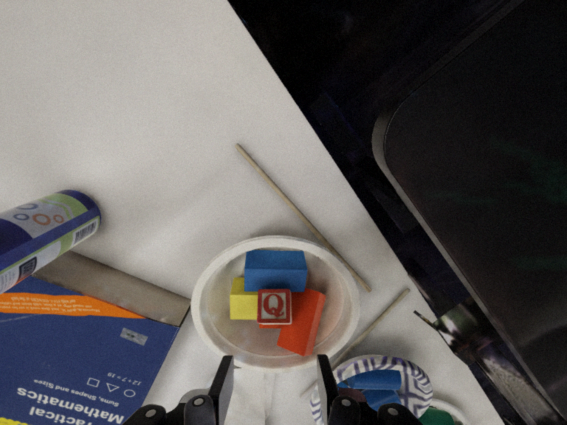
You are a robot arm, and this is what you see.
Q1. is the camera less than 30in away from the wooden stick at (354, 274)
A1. yes

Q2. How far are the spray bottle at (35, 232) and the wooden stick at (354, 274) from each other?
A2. 11.2in

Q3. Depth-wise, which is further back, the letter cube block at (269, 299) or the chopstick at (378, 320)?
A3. the chopstick

